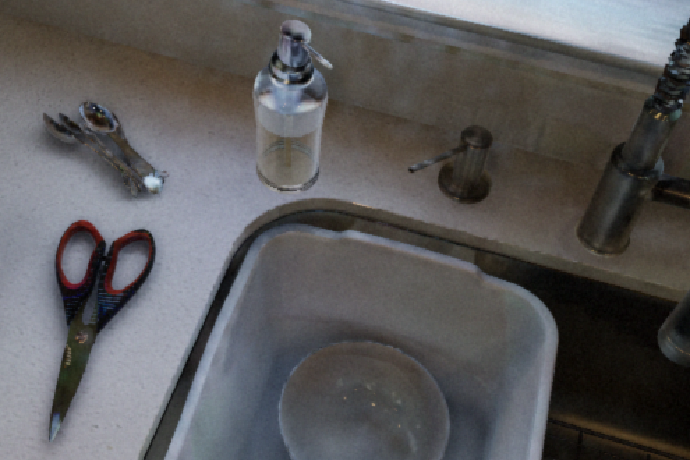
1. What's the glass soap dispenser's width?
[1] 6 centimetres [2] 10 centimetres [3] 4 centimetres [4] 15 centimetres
[1]
